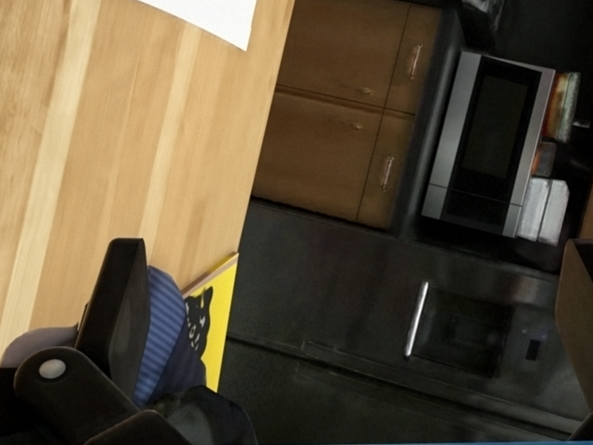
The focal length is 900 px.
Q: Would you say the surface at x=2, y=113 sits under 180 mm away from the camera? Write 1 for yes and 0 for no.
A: 0
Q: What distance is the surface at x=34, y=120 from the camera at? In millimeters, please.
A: It's 417 mm away.
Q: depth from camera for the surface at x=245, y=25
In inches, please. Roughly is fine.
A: I'd estimate 25 in.
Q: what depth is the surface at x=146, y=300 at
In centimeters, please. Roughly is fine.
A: Roughly 19 cm from the viewpoint.
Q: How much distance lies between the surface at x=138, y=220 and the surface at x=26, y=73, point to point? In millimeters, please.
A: Straight line: 166 mm.
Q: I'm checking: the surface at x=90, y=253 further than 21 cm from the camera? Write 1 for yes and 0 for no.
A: 1
